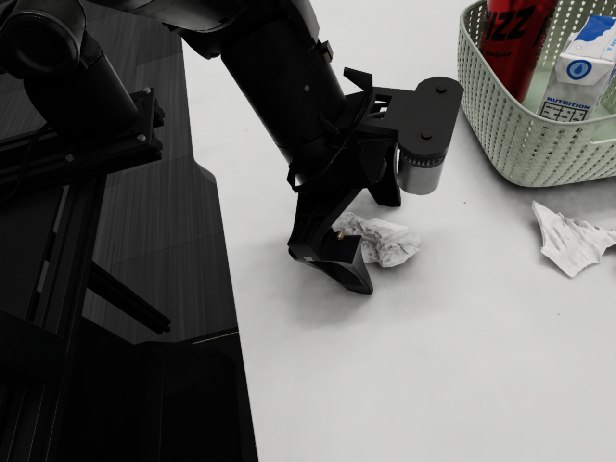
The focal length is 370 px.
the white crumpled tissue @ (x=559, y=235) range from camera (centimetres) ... 29.8
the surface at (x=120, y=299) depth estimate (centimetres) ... 73.1
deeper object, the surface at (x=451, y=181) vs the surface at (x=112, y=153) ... surface at (x=112, y=153)
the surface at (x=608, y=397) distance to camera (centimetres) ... 24.2
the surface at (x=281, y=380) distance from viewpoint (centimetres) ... 28.6
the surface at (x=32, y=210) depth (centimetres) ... 47.2
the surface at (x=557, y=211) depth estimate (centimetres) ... 32.9
